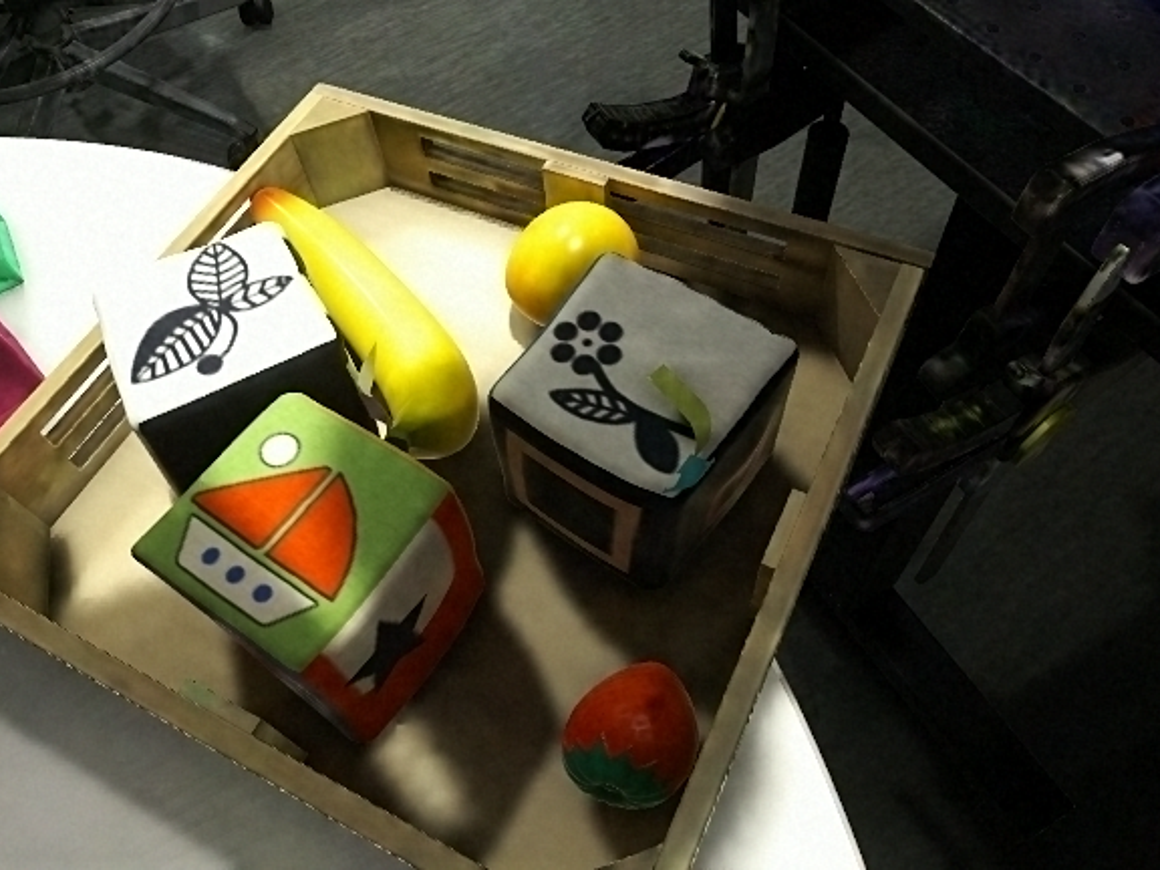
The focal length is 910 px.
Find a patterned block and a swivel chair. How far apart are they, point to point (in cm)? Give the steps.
Patterned block: at (627, 379), depth ≈ 30.6 cm
Swivel chair: at (43, 87), depth ≈ 138.3 cm
Offset in the image plane ≈ 94.1 cm
Depth offset = 138.3 - 30.6 = 107.7 cm
Distance = √(offset in the image plane² + depth offset²) = √(94.1² + 107.7²) = 143.0 cm
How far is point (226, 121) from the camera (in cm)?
153.3
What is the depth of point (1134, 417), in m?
1.19
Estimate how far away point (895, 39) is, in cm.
43.5
